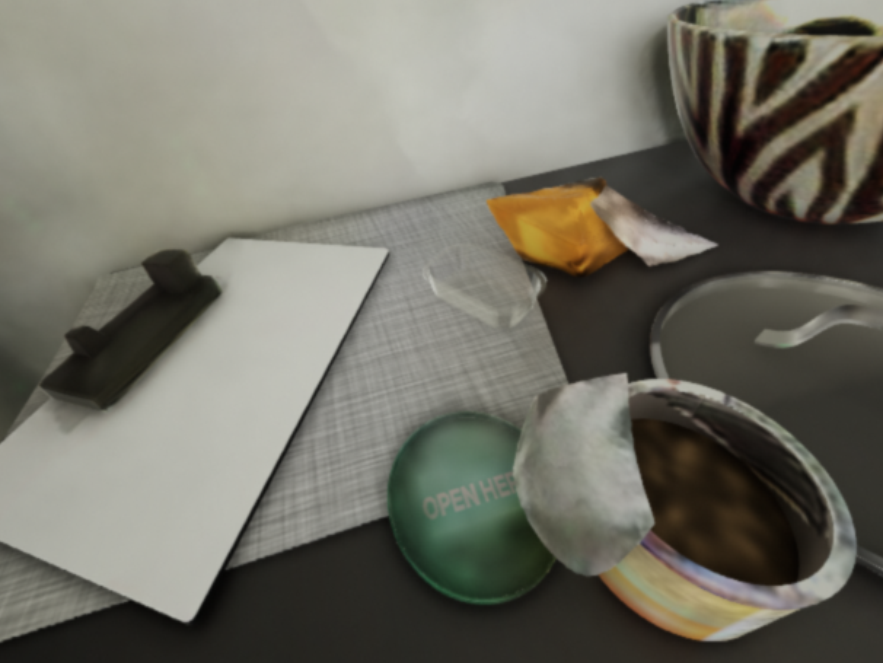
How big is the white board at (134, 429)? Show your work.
Actual span ≈ 30.1 cm
Edges: (62, 569), (234, 239)
Span in the image = √((234 - 62)² + (569 - 239)²) = 372 px
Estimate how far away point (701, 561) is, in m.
0.155
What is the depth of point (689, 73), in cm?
32.7
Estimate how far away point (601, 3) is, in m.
0.404
